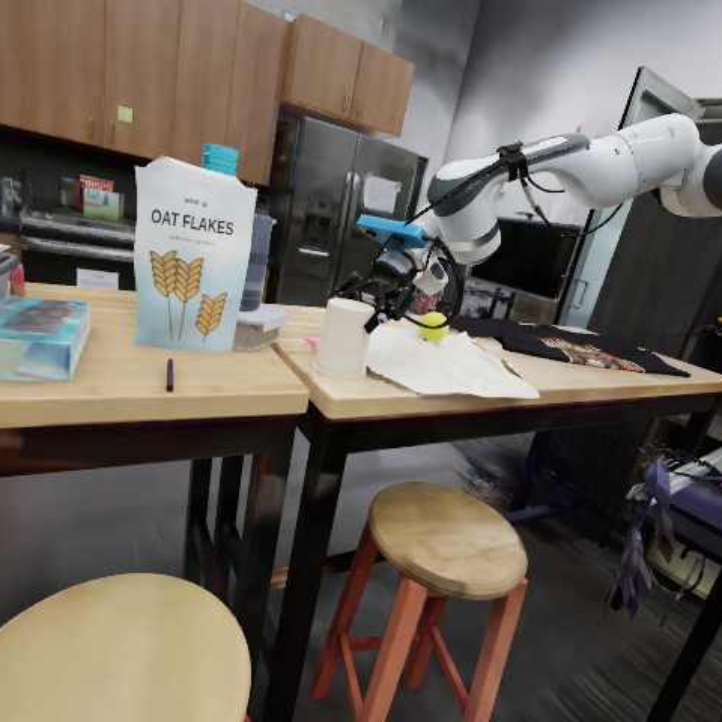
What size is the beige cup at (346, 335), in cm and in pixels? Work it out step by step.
Real size ≈ 13.6 cm
Edges: (337, 377), (355, 301)
Size in the image = √((355 - 337)² + (377 - 301)²) = 78 px
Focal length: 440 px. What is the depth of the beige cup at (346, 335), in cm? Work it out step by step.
Depth = focal length × real size / size in the image = 440 × 13.6 / 78 = 76.7 cm
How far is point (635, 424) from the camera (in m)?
1.95
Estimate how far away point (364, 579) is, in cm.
103.7
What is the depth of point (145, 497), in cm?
178.5
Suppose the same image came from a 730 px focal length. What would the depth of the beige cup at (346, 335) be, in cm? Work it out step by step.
Depth = focal length × real size / size in the image = 730 × 13.6 / 78 = 127.3 cm
